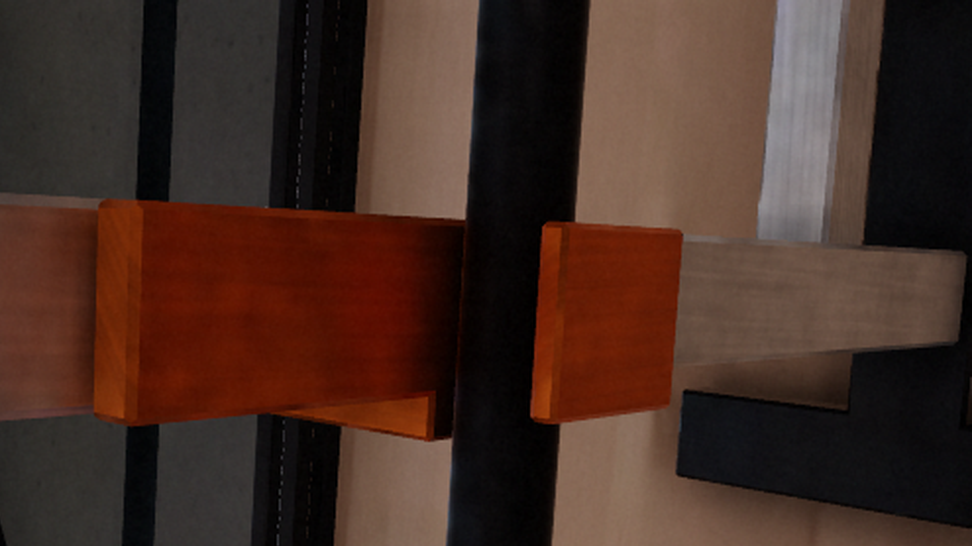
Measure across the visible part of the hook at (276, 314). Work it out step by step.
Physical span ≈ 2.0 cm
Endpoints: (271, 414), (282, 208)
Span in the image = sqrt((282 - 271)^2 + (414 - 208)^2) = 206 px
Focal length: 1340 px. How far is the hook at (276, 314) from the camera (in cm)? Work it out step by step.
Depth = focal length * physical span / span in the image = 1340 * 2.0 / 206 = 13.0 cm
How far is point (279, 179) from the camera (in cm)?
41.7
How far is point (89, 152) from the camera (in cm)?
189.7
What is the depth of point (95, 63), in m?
1.875
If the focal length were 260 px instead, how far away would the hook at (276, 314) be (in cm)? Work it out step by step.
Depth = focal length * physical span / span in the image = 260 * 2.0 / 206 = 2.5 cm
